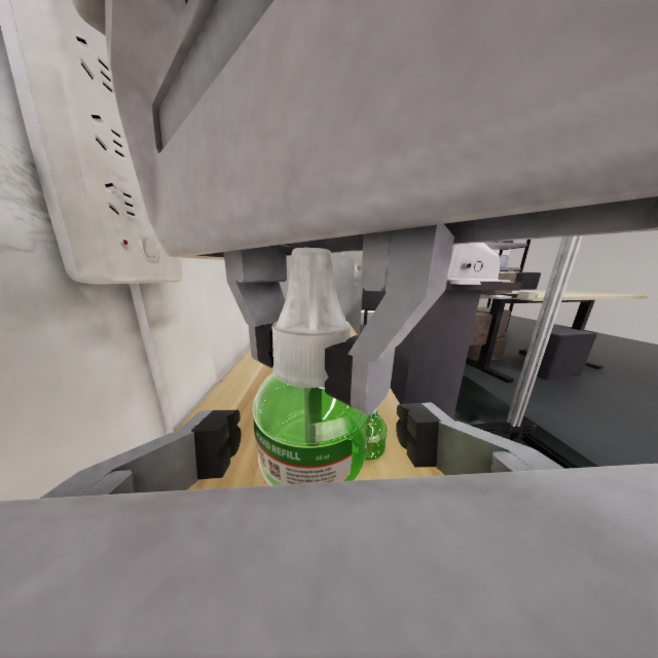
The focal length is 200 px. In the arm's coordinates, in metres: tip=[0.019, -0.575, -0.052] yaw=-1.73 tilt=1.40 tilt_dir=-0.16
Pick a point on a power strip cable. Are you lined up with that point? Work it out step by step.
Power strip cable: pixel (168, 422)
Going straight down, the gripper lands at: (320, 432)
Offset right in the image ≈ -0.175 m
Offset up in the image ≈ 0.127 m
Image right, in the arm's axes = (cos(yaw), sin(yaw)) = (cos(-1.73), sin(-1.73)) = (-0.159, -0.987)
Image up, in the arm's axes = (-sin(yaw), cos(yaw)) = (0.987, -0.159)
Move = offset right * image right + offset up * image up = -0.175 * (-0.159, -0.987) + 0.127 * (0.987, -0.159) = (0.153, 0.153) m
New position = tip + move = (0.019, -0.575) + (0.153, 0.153) = (0.172, -0.422) m
Distance to move = sqrt(0.153^2 + 0.153^2) = 0.216 m
Lined up (within 0.02 m)? 0.216 >= 0.02, so no
